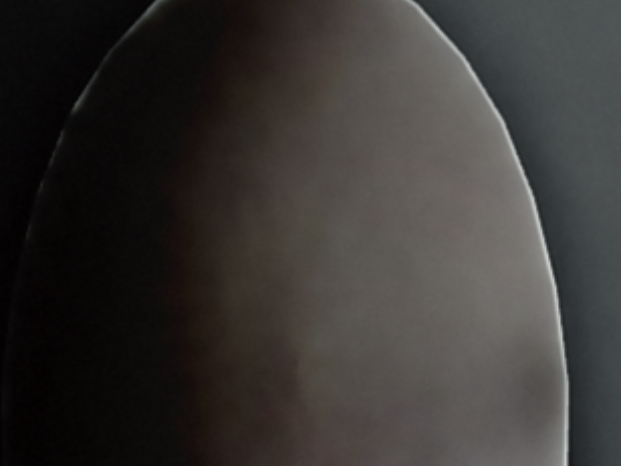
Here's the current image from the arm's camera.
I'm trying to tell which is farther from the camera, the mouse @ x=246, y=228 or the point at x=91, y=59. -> The point at x=91, y=59.
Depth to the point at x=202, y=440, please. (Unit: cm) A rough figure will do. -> Approx. 11 centimeters.
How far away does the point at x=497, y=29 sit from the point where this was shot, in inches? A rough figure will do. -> Approx. 6 inches.
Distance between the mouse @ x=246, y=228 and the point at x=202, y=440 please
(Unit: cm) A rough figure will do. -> Approx. 2 centimeters.
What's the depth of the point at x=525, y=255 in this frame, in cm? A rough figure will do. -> Approx. 13 centimeters.
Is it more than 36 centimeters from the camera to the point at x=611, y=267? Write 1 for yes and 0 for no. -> 0
